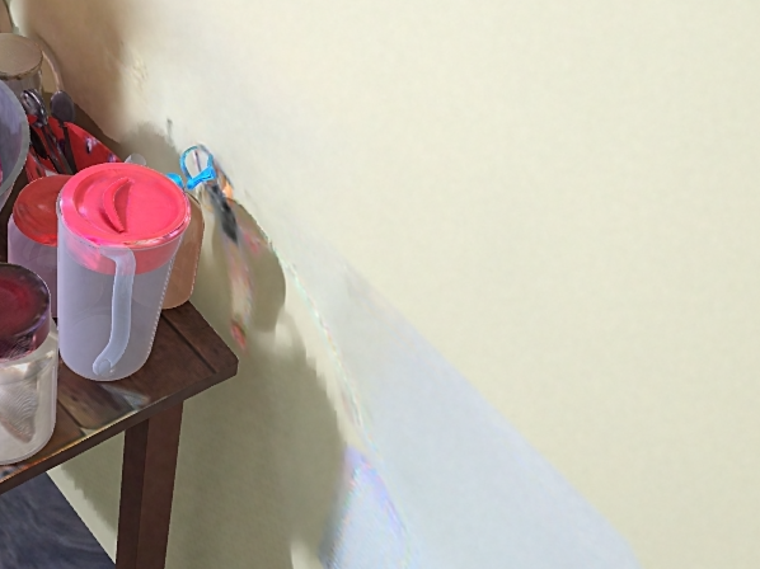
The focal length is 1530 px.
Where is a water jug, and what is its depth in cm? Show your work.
Location: (99, 302)
Opposite edges: (57, 276), (162, 306)
Apparent size = √((162 - 57)² + (306 - 276)²) = 109 px
Physical size ≈ 11.9 cm
Depth = focal length × physical size / apparent size = 1530 × 11.9 / 109 = 167.0 cm
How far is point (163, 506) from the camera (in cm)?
202.4
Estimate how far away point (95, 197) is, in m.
1.607
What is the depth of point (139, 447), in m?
1.917
